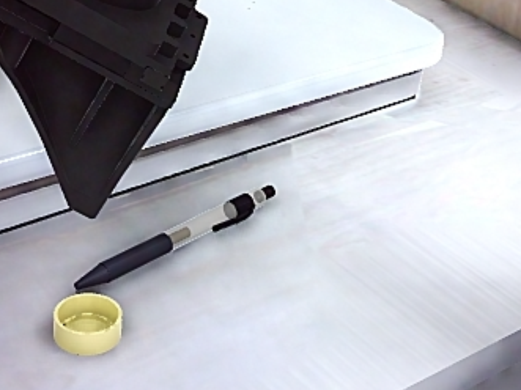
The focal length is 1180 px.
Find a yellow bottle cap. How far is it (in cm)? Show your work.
Position in the image: (99, 323)
Opposite edges: (53, 324), (121, 324)
Size in pixels = 121 − 53 = 68 px
Actual size ≈ 3.0 cm
Distance from the camera = focal length × actual size ÷ size in pixels = 1180 × 3.0 ÷ 68 = 52.1 cm
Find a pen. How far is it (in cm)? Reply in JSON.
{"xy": [243, 211], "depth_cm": 65.2}
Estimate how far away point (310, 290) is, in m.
0.61
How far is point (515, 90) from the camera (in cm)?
84.9
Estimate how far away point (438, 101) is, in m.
0.82
